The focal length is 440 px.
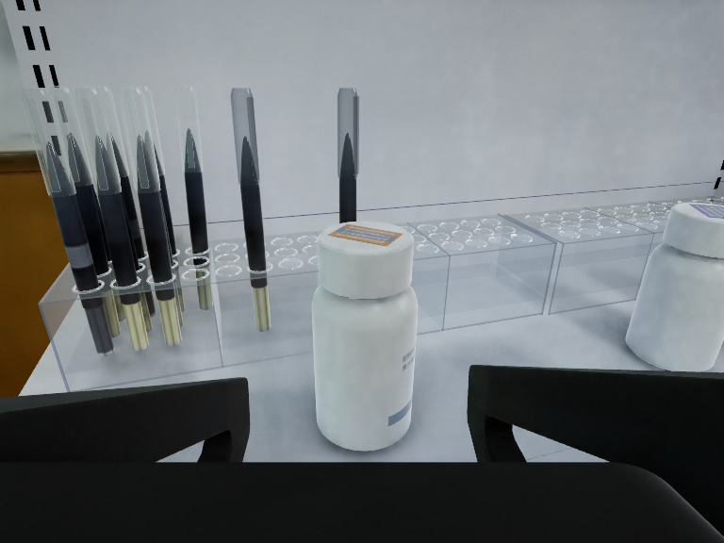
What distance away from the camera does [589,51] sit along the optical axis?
425 millimetres

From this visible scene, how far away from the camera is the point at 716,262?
0.749 feet

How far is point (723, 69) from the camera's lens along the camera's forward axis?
0.481 meters

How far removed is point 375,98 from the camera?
1.255 feet

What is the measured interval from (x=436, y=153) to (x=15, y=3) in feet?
1.084

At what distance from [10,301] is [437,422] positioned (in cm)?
46.5

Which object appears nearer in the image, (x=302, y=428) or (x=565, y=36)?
(x=302, y=428)

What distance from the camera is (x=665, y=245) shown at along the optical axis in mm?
250

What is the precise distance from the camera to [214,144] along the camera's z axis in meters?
0.359

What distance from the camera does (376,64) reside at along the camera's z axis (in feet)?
1.219

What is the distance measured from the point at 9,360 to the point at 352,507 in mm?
596

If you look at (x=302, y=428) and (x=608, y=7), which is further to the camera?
(x=608, y=7)

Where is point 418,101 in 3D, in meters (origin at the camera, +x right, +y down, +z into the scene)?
(0.050, -0.152, 0.395)

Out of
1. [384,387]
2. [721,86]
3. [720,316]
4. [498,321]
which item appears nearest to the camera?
[384,387]

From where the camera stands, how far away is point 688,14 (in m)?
0.442

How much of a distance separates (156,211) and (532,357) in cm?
22.5

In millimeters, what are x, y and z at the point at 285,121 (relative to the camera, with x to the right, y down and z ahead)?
(-64, -125, 368)
